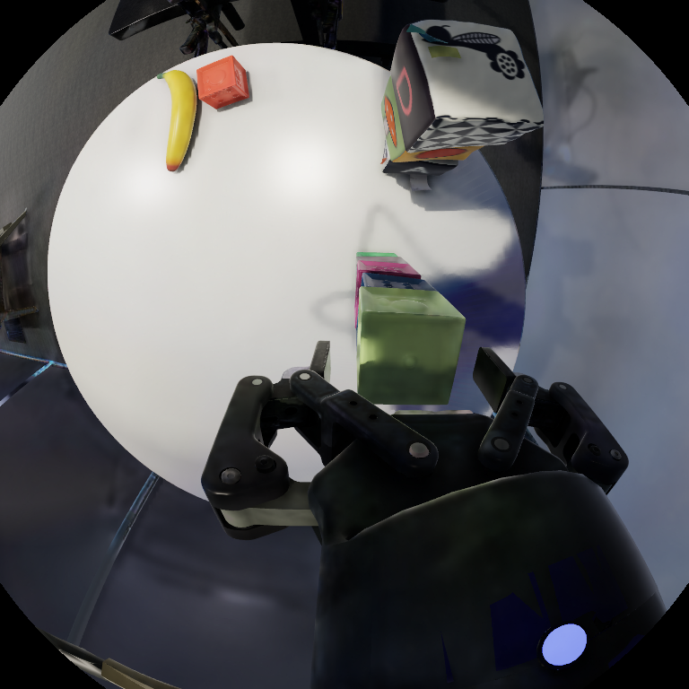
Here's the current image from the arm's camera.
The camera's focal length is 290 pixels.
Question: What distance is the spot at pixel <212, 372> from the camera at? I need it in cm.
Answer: It's about 46.9cm away.

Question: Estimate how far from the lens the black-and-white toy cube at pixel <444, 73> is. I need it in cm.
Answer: Depth: 10.5cm.

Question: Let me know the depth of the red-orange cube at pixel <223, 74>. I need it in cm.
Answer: About 22.9cm from the camera.

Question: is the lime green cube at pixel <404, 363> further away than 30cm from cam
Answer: no

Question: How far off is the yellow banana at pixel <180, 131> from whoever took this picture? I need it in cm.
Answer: Estimated at 27.5cm.

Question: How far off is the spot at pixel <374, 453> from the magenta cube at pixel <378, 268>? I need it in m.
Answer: Best guess: 0.205m.

